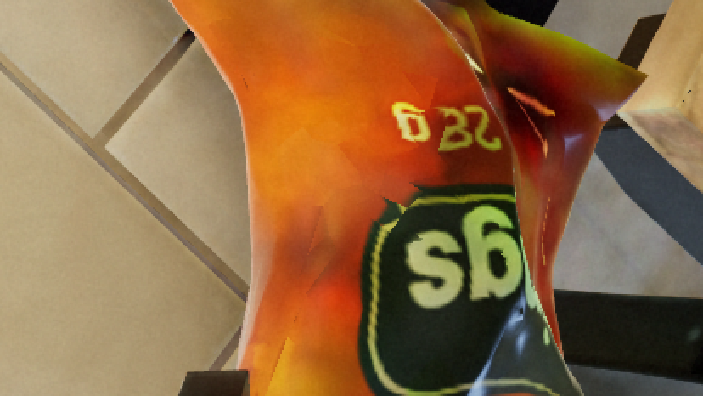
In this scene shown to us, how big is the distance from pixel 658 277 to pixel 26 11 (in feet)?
4.68

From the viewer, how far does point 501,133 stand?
23.2 centimetres

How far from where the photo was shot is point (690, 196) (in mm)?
569

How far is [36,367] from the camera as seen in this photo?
259 millimetres

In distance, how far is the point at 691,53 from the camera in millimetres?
506

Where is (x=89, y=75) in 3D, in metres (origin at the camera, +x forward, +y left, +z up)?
(0.266, 0.051, 0.024)

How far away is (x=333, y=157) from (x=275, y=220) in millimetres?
15

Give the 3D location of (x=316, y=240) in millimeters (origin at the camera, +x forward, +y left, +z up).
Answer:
(224, 6, -7)

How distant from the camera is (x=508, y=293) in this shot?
22.4 centimetres

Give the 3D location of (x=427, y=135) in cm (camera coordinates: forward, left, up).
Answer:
(23.3, -1.3, 1.1)

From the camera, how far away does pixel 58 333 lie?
262 mm

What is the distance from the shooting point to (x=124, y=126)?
27.0 centimetres

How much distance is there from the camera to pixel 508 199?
22.9 cm

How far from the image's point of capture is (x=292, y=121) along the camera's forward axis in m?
0.24
